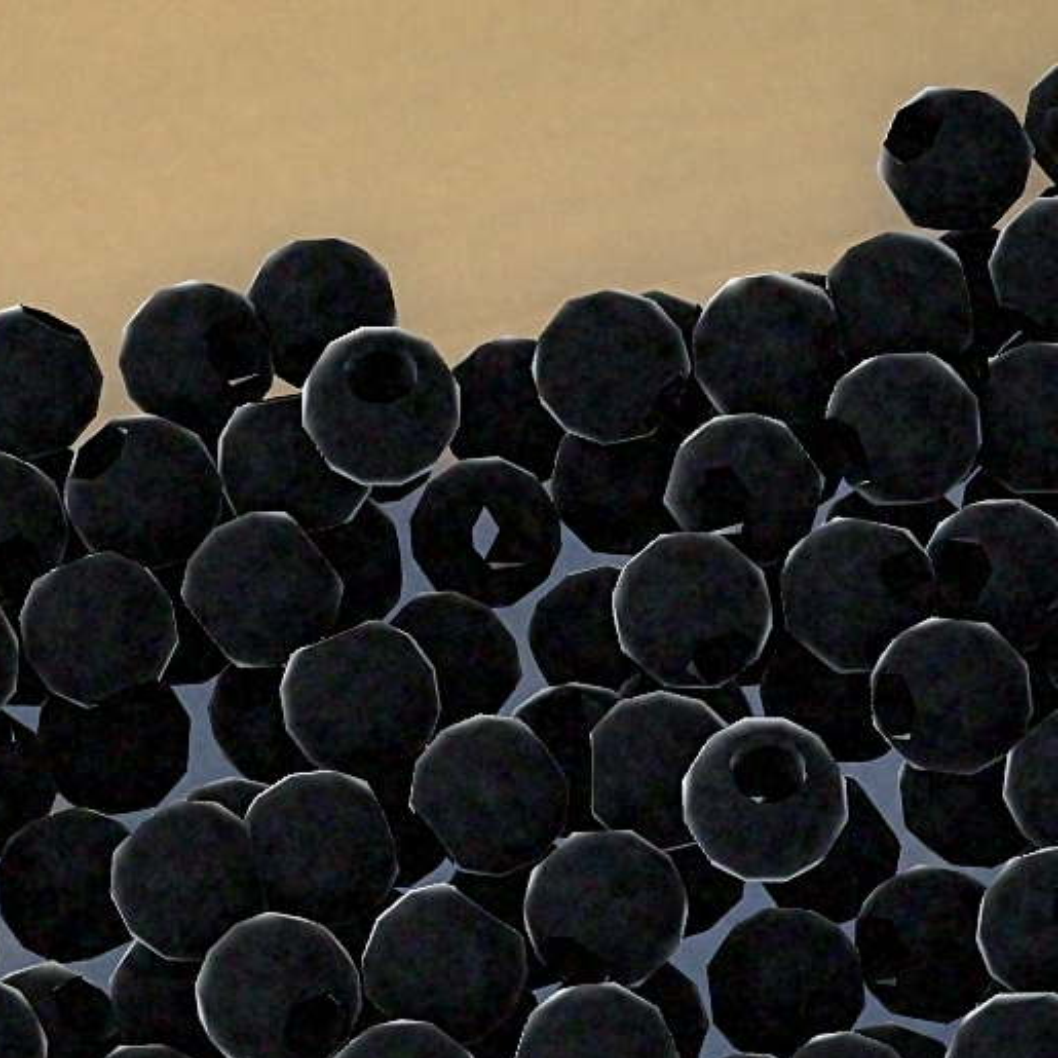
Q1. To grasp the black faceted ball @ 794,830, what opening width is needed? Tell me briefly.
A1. About 0.5 inches.

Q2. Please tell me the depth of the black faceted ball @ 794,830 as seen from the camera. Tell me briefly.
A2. About 20.1 inches from the camera.

